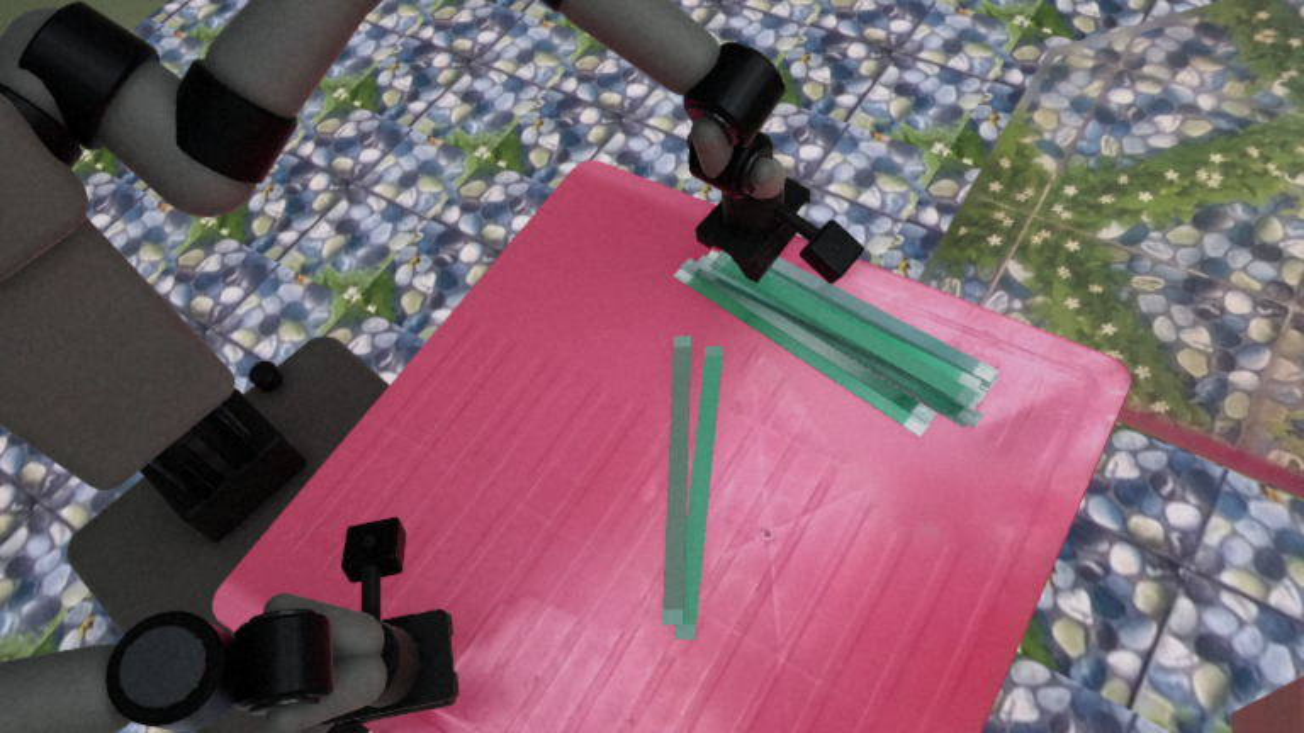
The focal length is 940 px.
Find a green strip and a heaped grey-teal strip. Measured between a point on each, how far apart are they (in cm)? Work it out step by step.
Green strip: at (868, 338), depth ≈ 92.2 cm
Heaped grey-teal strip: at (853, 301), depth ≈ 95.8 cm
Difference in the image plane ≈ 4.0 cm
Depth difference = 95.8 − 92.2 = 3.6 cm
Distance = √(difference in the image plane² + depth difference²) = √(4.0² + 3.6²) = 5.4 cm
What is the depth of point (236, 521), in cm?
125.1
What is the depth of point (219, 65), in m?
0.716
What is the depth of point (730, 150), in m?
0.757
